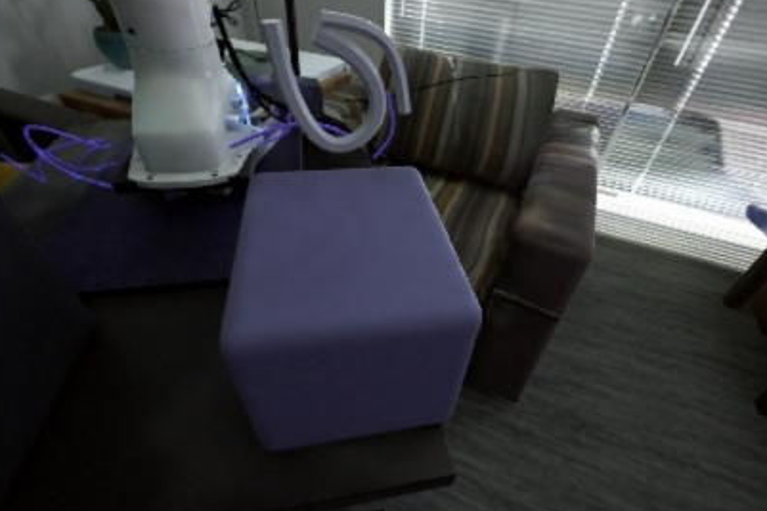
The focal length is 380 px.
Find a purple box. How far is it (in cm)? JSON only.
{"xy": [299, 355], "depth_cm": 22.7}
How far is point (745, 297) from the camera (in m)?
1.46
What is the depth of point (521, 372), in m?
1.01
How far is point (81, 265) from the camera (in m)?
0.44
